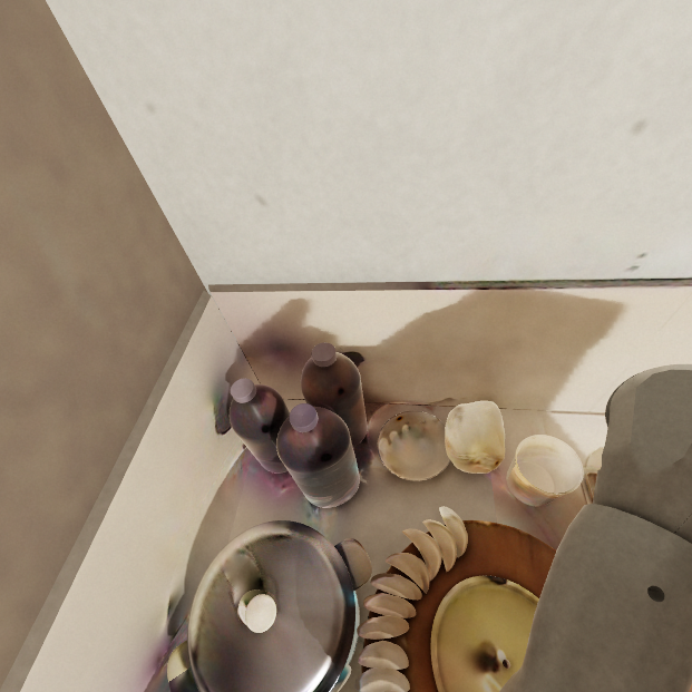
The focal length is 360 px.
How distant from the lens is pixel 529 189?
484mm

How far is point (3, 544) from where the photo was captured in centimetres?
33.9

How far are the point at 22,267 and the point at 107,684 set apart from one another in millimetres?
528

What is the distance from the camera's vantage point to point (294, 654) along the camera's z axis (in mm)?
460

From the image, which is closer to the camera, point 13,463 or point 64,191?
point 13,463

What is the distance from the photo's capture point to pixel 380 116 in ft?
1.43

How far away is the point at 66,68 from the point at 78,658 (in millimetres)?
680

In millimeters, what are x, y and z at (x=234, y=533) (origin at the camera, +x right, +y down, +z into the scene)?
(-247, 417, 778)

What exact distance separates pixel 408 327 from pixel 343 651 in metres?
0.53

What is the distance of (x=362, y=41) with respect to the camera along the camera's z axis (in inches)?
15.21

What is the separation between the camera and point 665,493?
0.29 metres

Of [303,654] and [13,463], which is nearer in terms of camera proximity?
[13,463]

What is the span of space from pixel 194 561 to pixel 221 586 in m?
0.16

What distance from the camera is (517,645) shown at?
0.50m

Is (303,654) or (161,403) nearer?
(303,654)

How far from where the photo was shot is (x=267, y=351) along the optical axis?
823 mm

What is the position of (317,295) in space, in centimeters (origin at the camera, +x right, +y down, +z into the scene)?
(-5.3, -9.2, 66.8)
